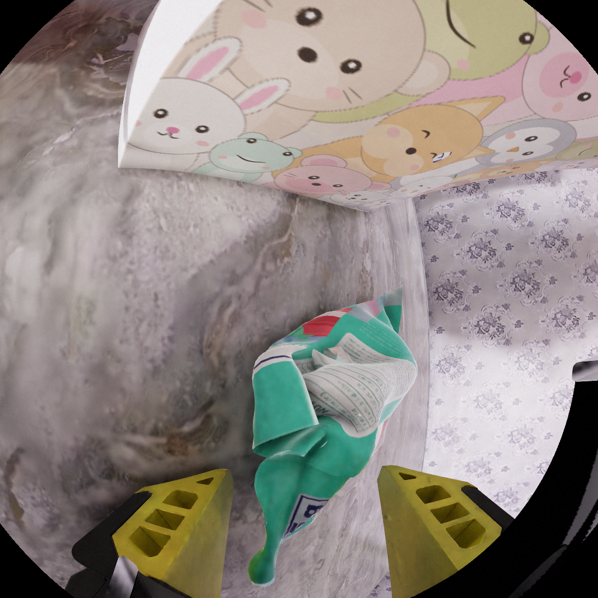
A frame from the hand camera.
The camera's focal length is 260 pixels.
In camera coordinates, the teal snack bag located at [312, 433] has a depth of 6.8cm.
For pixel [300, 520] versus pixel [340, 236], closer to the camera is pixel [300, 520].
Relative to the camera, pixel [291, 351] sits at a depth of 8.6cm.
